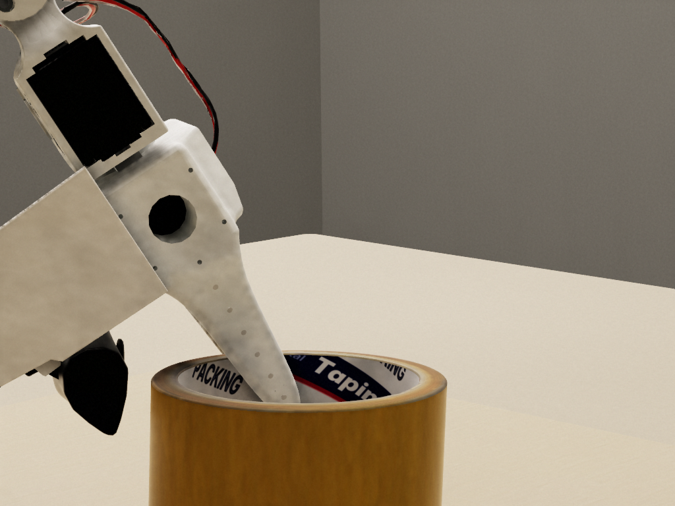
1. What depth does the camera see the point at (x=646, y=387) at?
0.941 m
2. what is distance of the point at (x=339, y=385) to the camera
0.573 m
3. What is the depth value of the point at (x=555, y=353)?
1.022 m
4. Camera-to-point at (x=308, y=311) range?
1.148 m
5. Seen from the camera, which is farther off, the point at (x=360, y=254) or the point at (x=575, y=401)?
The point at (x=360, y=254)
6. camera to the point at (x=180, y=468) distance pls
0.509 m
7. I need the actual distance from the point at (x=339, y=385) to the point at (x=308, y=311), not the on-screen one.
0.575 m
